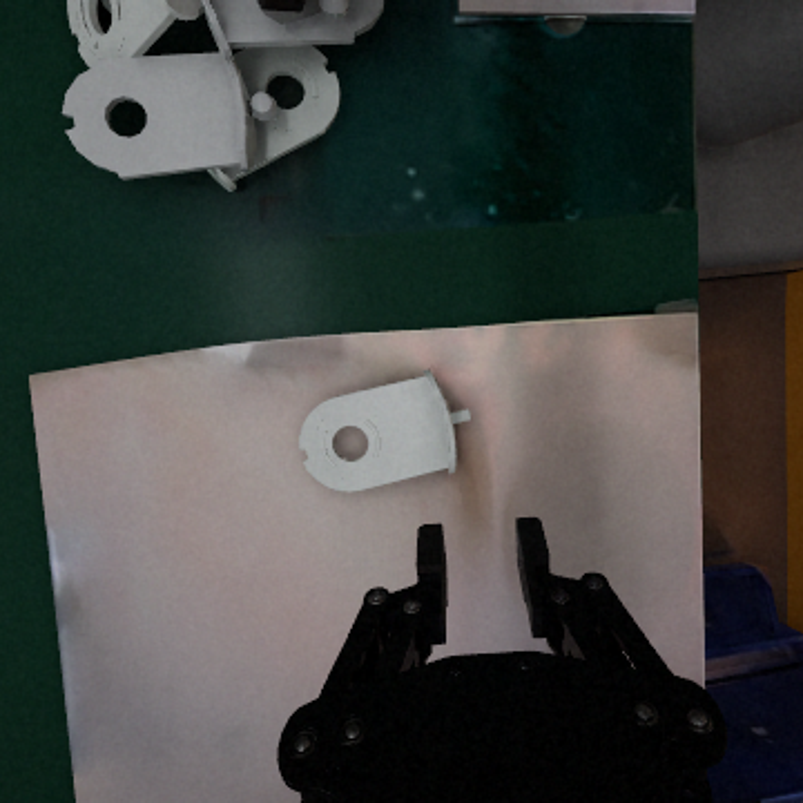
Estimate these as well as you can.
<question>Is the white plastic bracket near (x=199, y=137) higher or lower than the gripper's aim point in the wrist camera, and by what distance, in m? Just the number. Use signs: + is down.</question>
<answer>-0.114</answer>
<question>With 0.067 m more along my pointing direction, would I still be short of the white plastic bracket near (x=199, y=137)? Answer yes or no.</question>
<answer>yes</answer>
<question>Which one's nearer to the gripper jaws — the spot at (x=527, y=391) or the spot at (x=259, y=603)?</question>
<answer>spot at (x=527, y=391)</answer>
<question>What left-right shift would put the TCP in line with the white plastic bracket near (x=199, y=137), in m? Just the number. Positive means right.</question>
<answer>-0.130</answer>
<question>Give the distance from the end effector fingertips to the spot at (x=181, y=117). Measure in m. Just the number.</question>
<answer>0.251</answer>
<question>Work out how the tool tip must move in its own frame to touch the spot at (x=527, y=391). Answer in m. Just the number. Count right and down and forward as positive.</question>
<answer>0.038, 0.020, 0.153</answer>
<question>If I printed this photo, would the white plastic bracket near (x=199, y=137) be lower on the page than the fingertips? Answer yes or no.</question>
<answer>no</answer>
